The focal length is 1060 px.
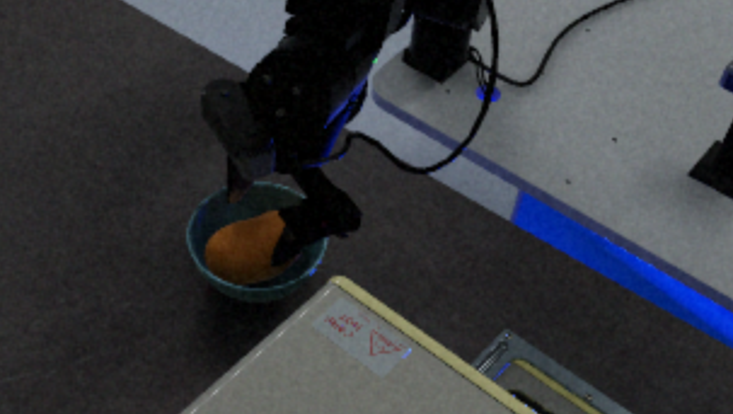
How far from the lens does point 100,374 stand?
847 millimetres

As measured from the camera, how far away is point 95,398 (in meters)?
0.832

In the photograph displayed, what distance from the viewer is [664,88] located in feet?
3.745

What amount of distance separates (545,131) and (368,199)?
205 mm

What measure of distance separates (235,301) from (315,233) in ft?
0.506

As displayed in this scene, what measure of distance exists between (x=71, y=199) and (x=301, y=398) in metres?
0.439

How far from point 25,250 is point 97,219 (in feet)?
0.238

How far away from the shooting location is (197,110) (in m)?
1.058

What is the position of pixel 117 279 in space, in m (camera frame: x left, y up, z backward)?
(0.219, -0.064, -0.911)

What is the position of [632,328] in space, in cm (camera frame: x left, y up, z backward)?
(-22.3, -10.3, -93.0)

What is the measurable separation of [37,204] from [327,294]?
0.407 m

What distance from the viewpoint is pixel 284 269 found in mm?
888

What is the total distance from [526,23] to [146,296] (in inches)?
21.40

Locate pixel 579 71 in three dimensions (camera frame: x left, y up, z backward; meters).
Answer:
(-0.220, 0.142, -1.149)

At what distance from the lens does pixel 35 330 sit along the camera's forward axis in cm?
86.8

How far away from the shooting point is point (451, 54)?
1.098 metres

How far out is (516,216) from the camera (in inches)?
51.64

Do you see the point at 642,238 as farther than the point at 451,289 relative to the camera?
Yes

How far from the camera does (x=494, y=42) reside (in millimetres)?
761
